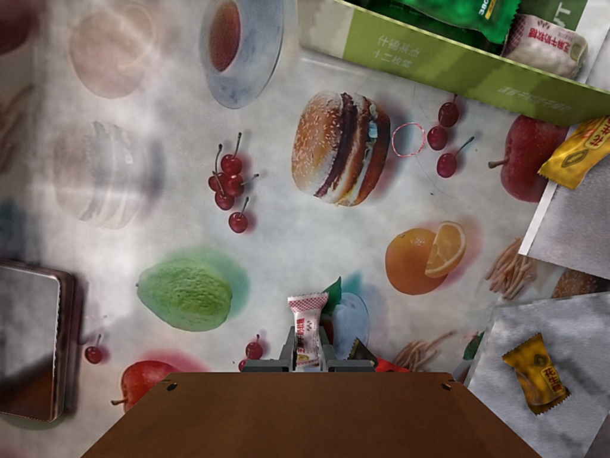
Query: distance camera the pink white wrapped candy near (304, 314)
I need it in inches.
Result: Roughly 6.4 inches
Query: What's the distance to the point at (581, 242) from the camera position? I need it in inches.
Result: Roughly 6.5 inches
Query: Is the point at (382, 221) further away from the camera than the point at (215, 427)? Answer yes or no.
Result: Yes
